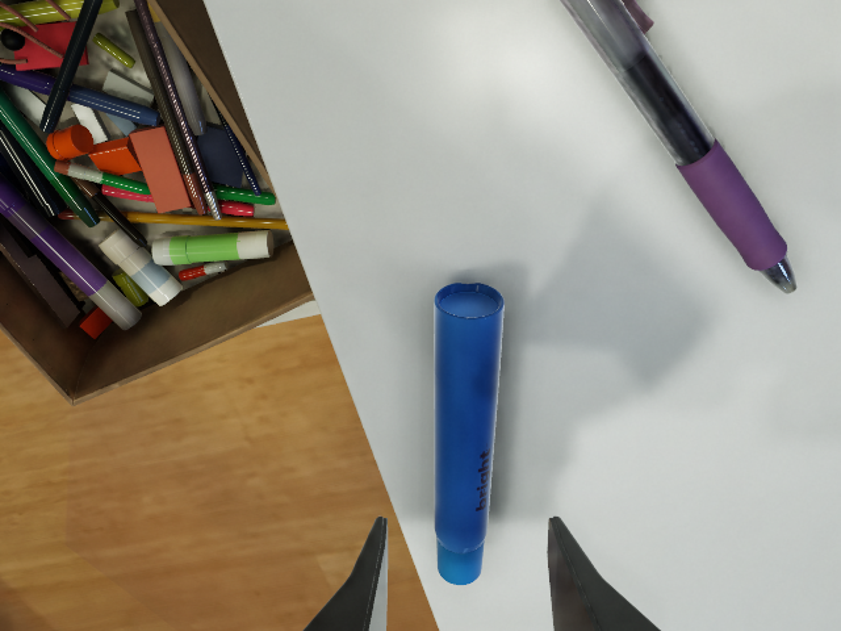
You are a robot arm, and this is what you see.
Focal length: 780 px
(1) With 29 in more along my pointing direction, would I still be short of the purple marker @ [46, 234]? Yes or no?
Solution: no
(2) Determine if the purple pen @ [710, 178] is positioned left of the end effector. Yes or no?
Solution: no
(3) What's the distance between the gripper's fingertips and the green writing implement @ [71, 168]?
Solution: 15.1 in
(4) Alignment to the purple marker @ [46, 234], two components please: lateral and vertical.
Solution: 9.8 in to the left, 1.3 in up
(5) left or right to line up w/ the yellow pencil @ [271, 221]?
Solution: left
